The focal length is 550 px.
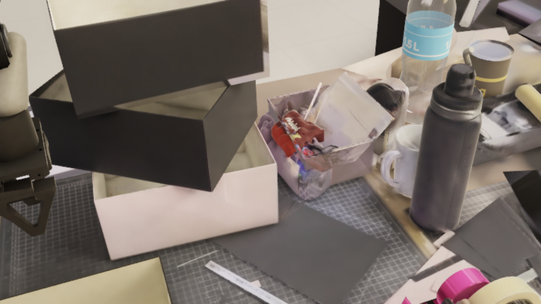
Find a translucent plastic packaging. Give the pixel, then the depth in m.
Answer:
[338,121], 0.995 m

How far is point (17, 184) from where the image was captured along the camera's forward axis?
559 millimetres

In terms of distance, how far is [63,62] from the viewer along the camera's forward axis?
0.64 meters

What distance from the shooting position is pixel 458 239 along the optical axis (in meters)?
0.82

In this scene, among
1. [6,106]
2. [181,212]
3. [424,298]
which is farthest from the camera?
[181,212]

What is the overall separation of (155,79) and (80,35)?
0.10m

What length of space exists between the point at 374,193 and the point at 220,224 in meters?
0.26

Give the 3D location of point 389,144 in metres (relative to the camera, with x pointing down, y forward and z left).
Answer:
(-0.013, 0.978, -0.210)

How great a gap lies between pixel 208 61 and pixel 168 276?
305 millimetres

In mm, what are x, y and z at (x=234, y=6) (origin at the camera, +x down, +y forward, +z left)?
(-181, 687, 45)

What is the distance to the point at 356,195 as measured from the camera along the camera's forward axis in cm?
90.4

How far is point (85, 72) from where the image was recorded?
2.162 feet

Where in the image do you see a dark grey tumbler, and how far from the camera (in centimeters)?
[454, 137], 72.4 centimeters

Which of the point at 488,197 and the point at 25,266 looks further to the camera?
the point at 488,197

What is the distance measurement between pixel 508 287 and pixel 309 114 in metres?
0.52

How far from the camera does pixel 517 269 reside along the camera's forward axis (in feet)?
2.51

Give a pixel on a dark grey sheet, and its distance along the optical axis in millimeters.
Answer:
(332, 247), 809 millimeters

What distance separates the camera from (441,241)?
812 mm

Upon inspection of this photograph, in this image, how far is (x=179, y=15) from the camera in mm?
667

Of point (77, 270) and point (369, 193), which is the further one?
point (369, 193)
